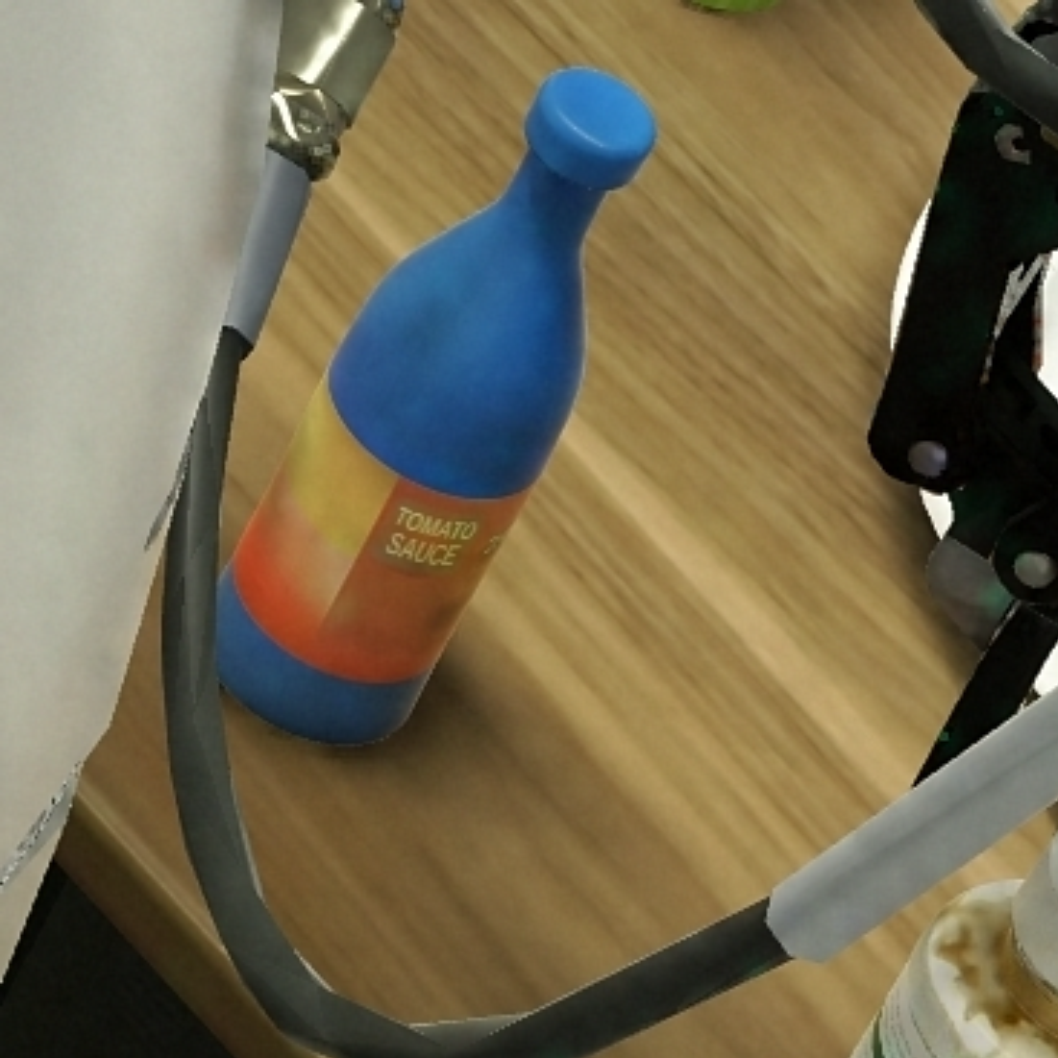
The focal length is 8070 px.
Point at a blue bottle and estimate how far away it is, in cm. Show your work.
Position in the image: (459, 402)
Edges: (338, 345), (550, 458)
Span in pixels = sqrt((550 - 338)**2 + (458 - 345)**2) = 240 px
Real span ~ 3.3 cm
Distance = focal length * real span / span in pixels = 8070 * 3.3 / 240 = 111.0 cm
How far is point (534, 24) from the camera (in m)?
1.26
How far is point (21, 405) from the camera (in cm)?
40.0
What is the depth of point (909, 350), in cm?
97.7
